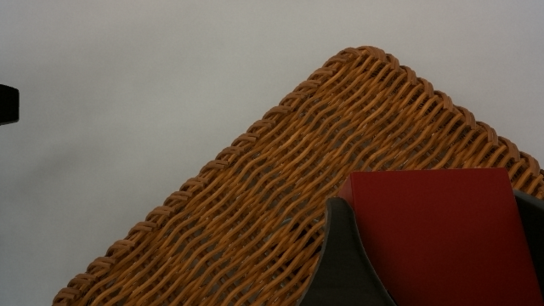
### Forward distance along the gripper's axis, fingertips to the brown wicker basket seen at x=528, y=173?
(A) 2.9 centimeters
(B) 6.1 centimeters
(C) 4.2 centimeters
B

### Which way is the brown wicker basket from the fingertips, left or right, and how far?
(A) left 8.2 centimeters
(B) right 8.2 centimeters
B

